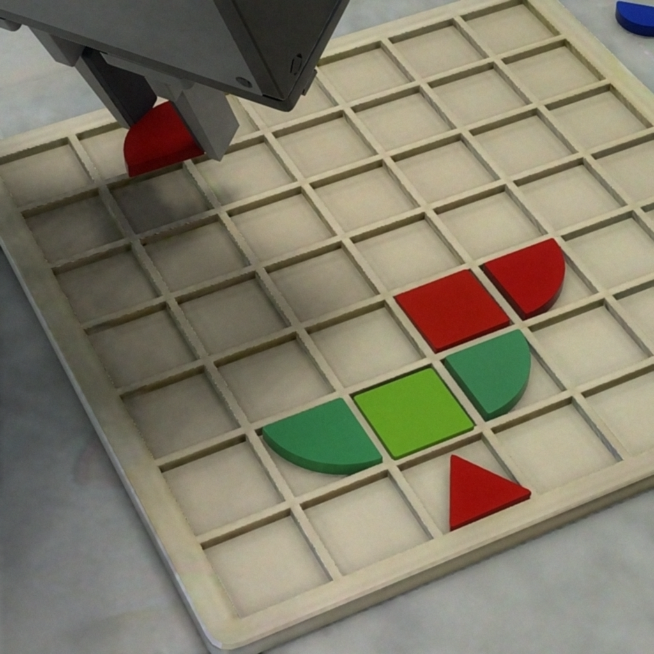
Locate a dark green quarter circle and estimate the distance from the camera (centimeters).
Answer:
[331,444], 45.6 centimeters

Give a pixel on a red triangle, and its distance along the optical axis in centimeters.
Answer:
[478,499], 44.2 centimeters

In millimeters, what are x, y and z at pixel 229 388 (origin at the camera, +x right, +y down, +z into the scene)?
(-28, 18, 478)

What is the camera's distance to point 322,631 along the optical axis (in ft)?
1.392

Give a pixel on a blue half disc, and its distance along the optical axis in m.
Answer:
(626, 12), 0.602 m

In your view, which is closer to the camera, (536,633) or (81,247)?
(536,633)

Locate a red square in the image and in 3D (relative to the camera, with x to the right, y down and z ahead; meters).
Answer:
[440, 314], at (0.033, -0.004, 0.491)

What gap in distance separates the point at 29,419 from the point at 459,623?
0.138 metres

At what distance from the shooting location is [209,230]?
0.526 meters

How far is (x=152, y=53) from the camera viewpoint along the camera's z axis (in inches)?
16.14

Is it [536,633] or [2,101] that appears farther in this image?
[2,101]

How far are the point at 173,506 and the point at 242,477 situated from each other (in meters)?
0.022

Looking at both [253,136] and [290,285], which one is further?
[253,136]

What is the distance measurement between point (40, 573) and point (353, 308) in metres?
0.122

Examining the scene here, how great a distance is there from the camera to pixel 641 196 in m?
0.534

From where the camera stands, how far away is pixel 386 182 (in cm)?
54.0

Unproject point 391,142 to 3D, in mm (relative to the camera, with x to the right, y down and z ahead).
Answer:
(21, -61, 555)

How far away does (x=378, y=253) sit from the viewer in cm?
51.7

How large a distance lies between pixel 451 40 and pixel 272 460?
204 mm

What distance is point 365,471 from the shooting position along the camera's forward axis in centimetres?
45.2

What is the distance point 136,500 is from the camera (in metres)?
0.447
